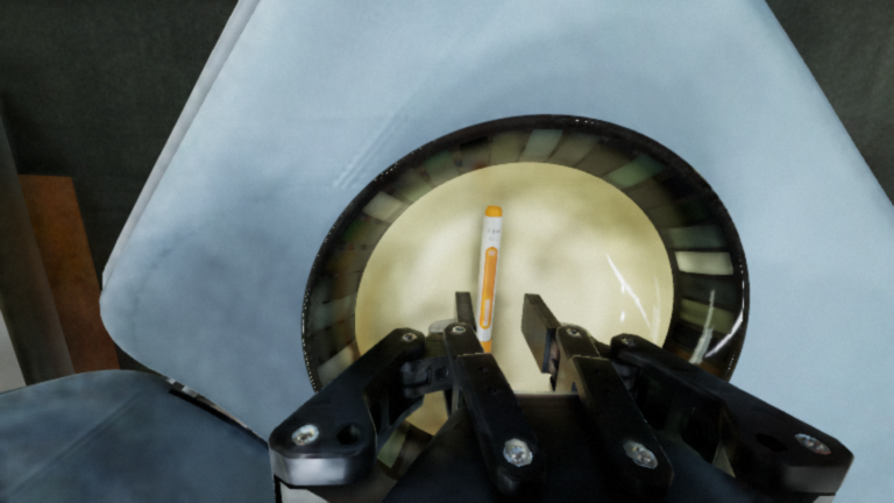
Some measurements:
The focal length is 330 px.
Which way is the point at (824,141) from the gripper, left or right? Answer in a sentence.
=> With the gripper as reference, the point at (824,141) sits to the right.
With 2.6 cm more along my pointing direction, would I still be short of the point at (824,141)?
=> yes
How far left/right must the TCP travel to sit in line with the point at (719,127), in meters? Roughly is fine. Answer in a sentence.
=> Taken left-right from the claw, the point at (719,127) is located 0.12 m to the right.
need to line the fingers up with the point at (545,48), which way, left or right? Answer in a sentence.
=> To center on the point at (545,48), the arm must translate right.
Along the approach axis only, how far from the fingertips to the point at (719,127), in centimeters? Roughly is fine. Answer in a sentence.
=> Projected onto the approach axis, the distance from the fingertips to the point at (719,127) comes to 3 cm.
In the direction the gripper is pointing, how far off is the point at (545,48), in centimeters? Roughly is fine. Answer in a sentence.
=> The forward distance from the fingertips along the approach axis to the point at (545,48) is 2 cm.
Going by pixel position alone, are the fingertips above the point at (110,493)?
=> Yes.
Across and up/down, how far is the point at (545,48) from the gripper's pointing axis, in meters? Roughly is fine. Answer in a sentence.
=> To line the gripper up with the point at (545,48) in its own frame, it should move 0.02 m to the right and 0.13 m up.
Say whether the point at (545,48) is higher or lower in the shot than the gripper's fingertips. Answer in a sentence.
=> The point at (545,48) is higher in the shot.
